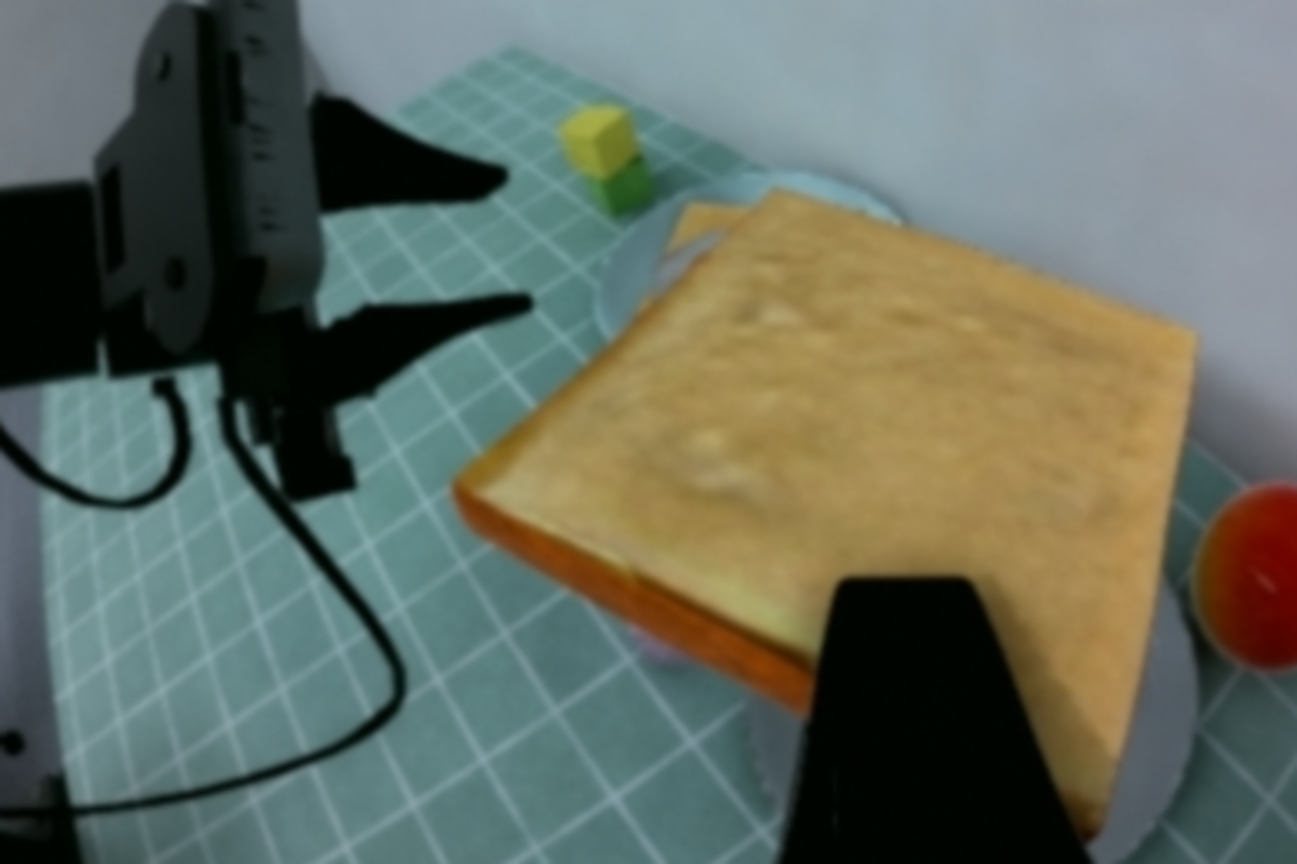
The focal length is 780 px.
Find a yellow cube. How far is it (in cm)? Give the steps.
Pixel: (605, 131)
Edges: (566, 153), (633, 131)
Size in pixels = √((633 - 566)² + (153 - 131)²) = 71 px
True size ≈ 4.6 cm
Depth = focal length × true size / size in pixels = 780 × 4.6 / 71 = 50.5 cm
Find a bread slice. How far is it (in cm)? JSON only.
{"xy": [775, 452], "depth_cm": 13.0}
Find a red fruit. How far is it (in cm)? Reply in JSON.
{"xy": [1285, 562], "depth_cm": 19.8}
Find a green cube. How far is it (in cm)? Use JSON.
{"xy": [631, 181], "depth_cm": 50.1}
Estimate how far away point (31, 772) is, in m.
1.212
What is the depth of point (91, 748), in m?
0.363
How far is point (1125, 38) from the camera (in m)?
0.226
